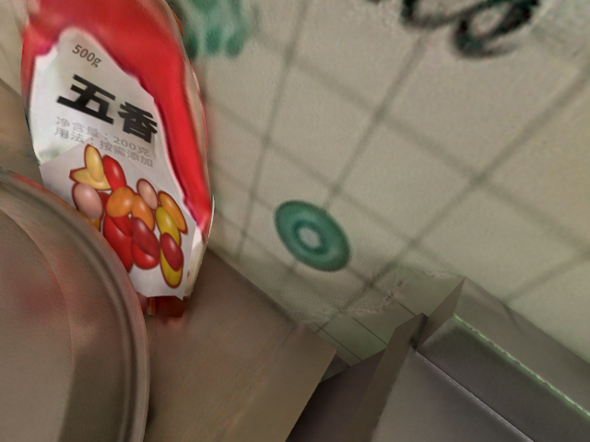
**Question:** For this image, is point (111,222) less than 10 centimetres away from the camera? Write 1 for yes and 0 for no.
**Answer:** 0

**Question:** Between point (160,61) and point (0,398), what's the distance?
**Answer:** Best guess: 18.7 centimetres.

**Question:** Guess how far point (70,404) is from the lens.
**Answer:** 16.6 centimetres.

